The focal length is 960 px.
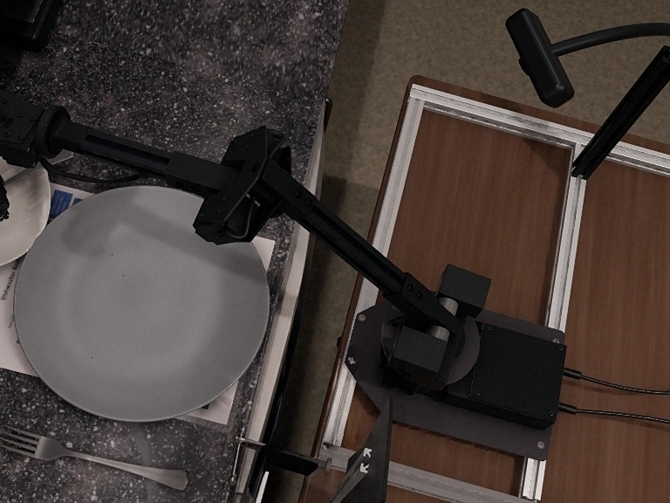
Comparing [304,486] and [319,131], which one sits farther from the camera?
[319,131]

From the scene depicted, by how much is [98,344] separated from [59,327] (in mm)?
44

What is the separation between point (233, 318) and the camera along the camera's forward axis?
102.6 cm

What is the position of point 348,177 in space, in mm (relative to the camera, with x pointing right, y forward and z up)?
(30, 2173, 166)

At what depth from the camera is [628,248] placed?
1173 millimetres

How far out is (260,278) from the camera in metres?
1.041

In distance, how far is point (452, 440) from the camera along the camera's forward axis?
3.425 ft

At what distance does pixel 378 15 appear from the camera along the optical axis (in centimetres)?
237.2

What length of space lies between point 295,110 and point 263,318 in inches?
10.89

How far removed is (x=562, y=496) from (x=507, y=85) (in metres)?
1.480

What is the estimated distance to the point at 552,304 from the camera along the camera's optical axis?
3.627 ft

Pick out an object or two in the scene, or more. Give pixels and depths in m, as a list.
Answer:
- grey plate (81, 292): 1.013 m
- silver fork (49, 451): 0.948 m

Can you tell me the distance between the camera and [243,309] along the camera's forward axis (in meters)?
1.029

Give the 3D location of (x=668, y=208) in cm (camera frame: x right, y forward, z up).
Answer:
(41.4, 120.4, 5.4)

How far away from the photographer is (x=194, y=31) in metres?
1.180

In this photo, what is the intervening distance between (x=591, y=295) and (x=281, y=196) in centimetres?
48.8

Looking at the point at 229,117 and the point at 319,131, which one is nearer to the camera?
the point at 229,117

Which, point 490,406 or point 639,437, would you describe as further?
point 639,437
